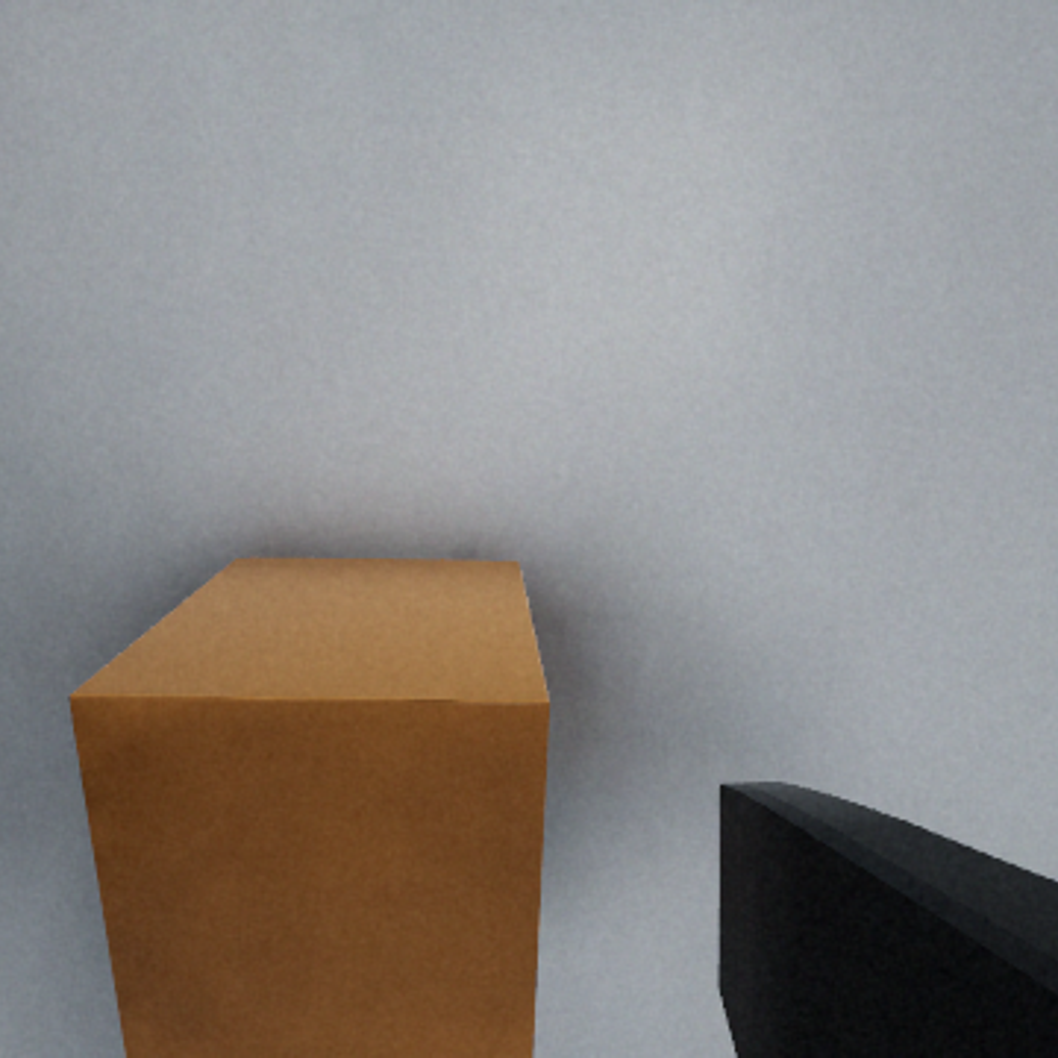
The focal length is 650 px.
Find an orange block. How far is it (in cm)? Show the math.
Position in the image: (239, 874)
Endpoints: (85, 808), (546, 808)
Apparent size = 546 − 85 = 461 px
Physical size ≈ 4.0 cm
Depth = focal length × physical size / apparent size = 650 × 4.0 / 461 = 5.6 cm
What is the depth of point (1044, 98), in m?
0.078
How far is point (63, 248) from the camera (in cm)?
8.2
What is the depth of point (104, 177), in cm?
8.0
